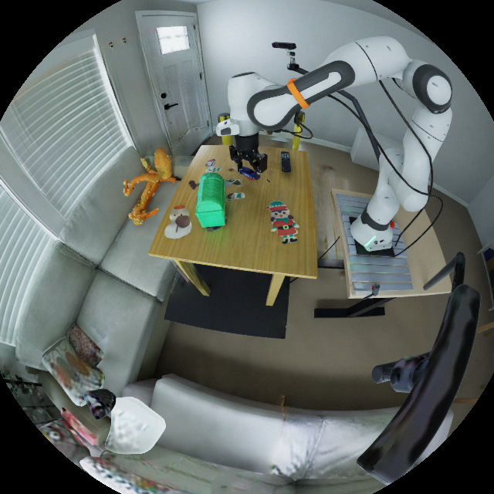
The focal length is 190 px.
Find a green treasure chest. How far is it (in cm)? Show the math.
Position in the image: (211, 201)
Endpoints: (196, 199), (225, 200)
Size in pixels = sqrt((225 - 196)^2 + (200 - 199)^2) = 29 px
Physical size: about 8.0 cm
Depth = focal length * physical size / size in pixels = 190 * 8.0 / 29 = 52.4 cm
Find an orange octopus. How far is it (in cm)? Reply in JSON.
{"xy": [163, 159], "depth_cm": 132.9}
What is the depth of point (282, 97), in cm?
29.9
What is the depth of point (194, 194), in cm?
64.5
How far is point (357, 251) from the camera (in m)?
0.691
